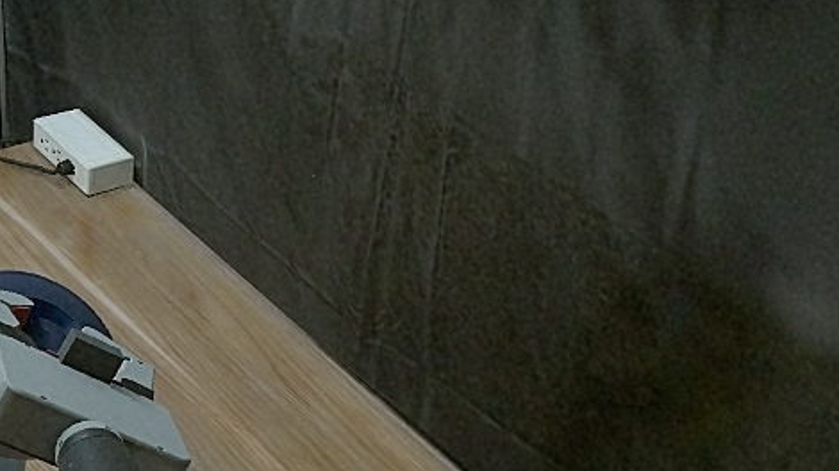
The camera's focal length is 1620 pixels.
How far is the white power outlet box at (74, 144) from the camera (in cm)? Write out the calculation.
Actual span ≈ 14.7 cm
Edge pixels: (44, 117), (121, 187)
Span in pixels = √((121 - 44)² + (187 - 117)²) = 104 px
Distance = focal length · actual span / span in pixels = 1620 · 14.7 / 104 = 229.0 cm
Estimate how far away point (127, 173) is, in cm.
218.2
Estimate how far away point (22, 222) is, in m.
2.09
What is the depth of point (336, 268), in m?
1.93
